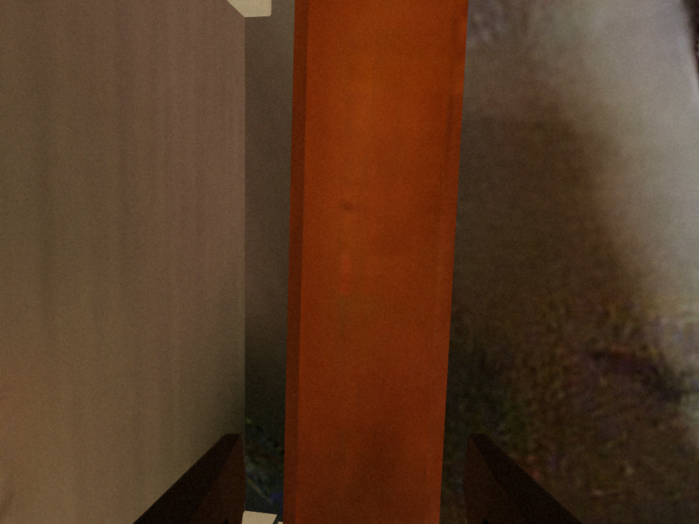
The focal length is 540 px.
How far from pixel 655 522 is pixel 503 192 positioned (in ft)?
0.852

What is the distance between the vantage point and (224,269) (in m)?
0.381

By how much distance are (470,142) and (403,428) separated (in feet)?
1.127

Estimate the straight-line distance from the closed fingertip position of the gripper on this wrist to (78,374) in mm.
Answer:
171

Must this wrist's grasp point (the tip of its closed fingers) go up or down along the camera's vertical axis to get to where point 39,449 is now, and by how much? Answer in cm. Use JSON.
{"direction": "down", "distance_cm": 3.4}

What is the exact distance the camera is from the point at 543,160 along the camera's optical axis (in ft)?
1.235

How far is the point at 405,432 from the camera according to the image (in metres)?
0.066

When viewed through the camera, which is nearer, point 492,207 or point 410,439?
point 410,439

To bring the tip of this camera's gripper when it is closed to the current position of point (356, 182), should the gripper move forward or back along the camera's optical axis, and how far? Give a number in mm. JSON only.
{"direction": "back", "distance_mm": 43}

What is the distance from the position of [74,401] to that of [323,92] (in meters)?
0.215

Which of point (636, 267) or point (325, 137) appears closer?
point (325, 137)

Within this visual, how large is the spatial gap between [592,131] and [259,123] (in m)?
0.237

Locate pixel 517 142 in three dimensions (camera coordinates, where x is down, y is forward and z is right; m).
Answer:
(-0.083, 0.378, 0.116)

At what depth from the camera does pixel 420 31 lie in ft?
0.199

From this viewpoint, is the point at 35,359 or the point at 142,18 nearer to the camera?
the point at 35,359

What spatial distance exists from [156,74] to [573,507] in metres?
0.399

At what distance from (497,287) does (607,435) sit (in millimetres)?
131

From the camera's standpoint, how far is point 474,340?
397 millimetres

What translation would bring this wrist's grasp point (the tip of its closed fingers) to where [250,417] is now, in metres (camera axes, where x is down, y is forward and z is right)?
(0.086, 0.328, -0.080)

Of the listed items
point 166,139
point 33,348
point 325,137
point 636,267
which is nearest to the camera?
point 325,137

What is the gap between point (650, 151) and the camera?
1.195ft

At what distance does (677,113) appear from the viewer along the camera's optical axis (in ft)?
1.178

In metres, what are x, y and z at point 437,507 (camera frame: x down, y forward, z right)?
(0.031, 0.068, 0.011)

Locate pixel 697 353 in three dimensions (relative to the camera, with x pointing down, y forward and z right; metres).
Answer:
(0.063, 0.372, 0.238)

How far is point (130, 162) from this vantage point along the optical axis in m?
0.262

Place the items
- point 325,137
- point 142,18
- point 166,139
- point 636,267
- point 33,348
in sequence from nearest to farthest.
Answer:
point 325,137, point 33,348, point 142,18, point 166,139, point 636,267

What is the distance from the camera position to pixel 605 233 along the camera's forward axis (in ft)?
1.228
